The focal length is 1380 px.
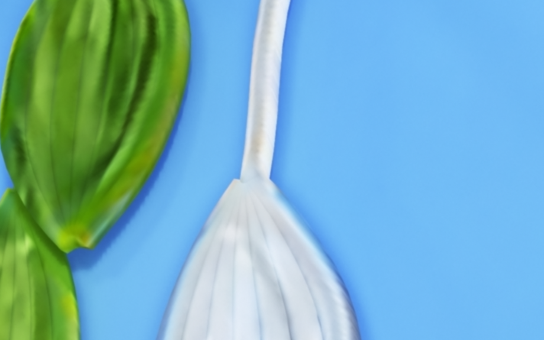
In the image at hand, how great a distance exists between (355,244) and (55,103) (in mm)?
75

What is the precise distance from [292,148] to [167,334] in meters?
0.045

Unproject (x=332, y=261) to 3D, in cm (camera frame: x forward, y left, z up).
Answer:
(26.0, -1.1, -1.7)

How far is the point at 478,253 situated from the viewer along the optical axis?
0.820 feet

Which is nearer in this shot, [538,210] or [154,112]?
[538,210]

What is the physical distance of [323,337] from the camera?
253 millimetres

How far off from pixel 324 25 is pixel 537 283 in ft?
0.239

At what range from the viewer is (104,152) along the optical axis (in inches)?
11.23

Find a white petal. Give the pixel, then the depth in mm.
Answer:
(268, 318), 257 mm

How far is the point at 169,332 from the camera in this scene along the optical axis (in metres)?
0.267

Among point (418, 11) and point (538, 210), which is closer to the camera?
point (538, 210)

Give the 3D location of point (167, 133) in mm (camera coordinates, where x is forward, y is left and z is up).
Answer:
(285, 22, 7)

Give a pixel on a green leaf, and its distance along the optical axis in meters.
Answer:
[87,71], 0.294 meters

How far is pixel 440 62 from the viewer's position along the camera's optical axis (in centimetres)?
26.7

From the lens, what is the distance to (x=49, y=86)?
296 millimetres

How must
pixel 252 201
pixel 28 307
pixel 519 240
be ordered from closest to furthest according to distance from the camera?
pixel 519 240 < pixel 252 201 < pixel 28 307

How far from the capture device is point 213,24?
0.296m

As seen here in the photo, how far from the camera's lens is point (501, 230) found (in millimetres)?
249

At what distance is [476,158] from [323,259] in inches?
1.35
